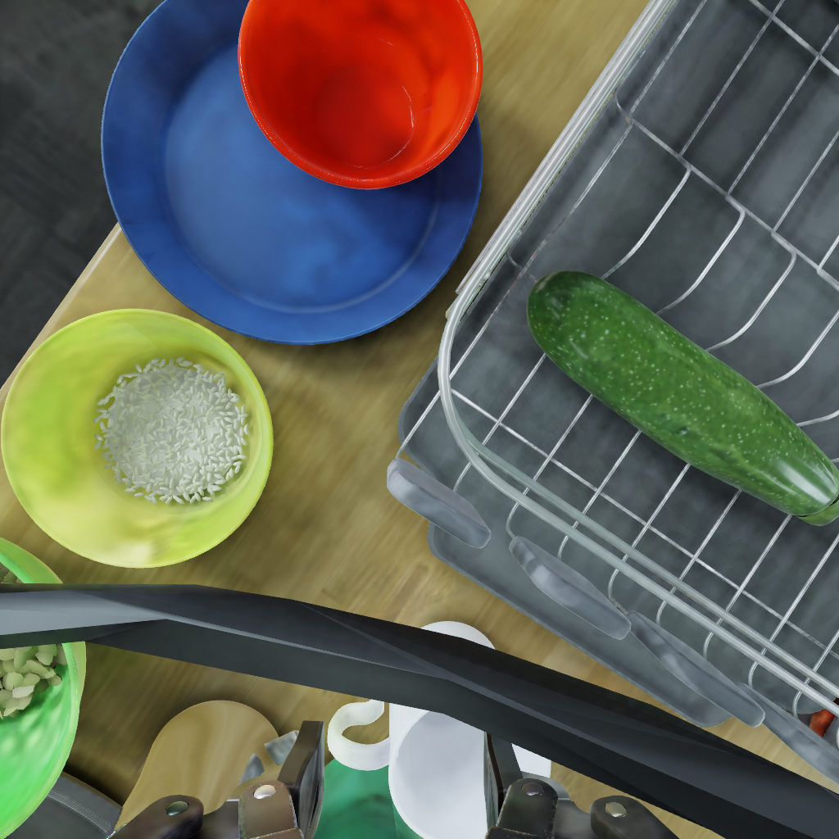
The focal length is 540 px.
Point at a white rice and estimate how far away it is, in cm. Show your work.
Location: (156, 438)
Endpoints: (143, 369), (203, 494)
Span in the image = sqrt((203 - 143)**2 + (494 - 369)**2) = 139 px
Physical span ~ 7.4 cm
Depth = focal length * physical span / span in the image = 540 * 7.4 / 139 = 28.7 cm
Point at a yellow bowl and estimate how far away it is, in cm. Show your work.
Location: (87, 351)
Endpoints: (137, 309), (137, 567)
Span in the image = 567 - 309 = 258 px
Physical span ~ 12.0 cm
Depth = focal length * physical span / span in the image = 540 * 12.0 / 258 = 25.1 cm
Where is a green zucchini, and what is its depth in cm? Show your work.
Location: (586, 331)
Endpoints: (656, 442), (716, 358)
Span in the image = sqrt((716 - 656)**2 + (442 - 358)**2) = 103 px
Physical span ~ 4.3 cm
Depth = focal length * physical span / span in the image = 540 * 4.3 / 103 = 22.5 cm
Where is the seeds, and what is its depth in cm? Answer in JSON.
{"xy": [12, 694], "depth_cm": 28.0}
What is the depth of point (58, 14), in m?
0.962
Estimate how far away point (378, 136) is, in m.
0.291
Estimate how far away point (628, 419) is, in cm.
24.2
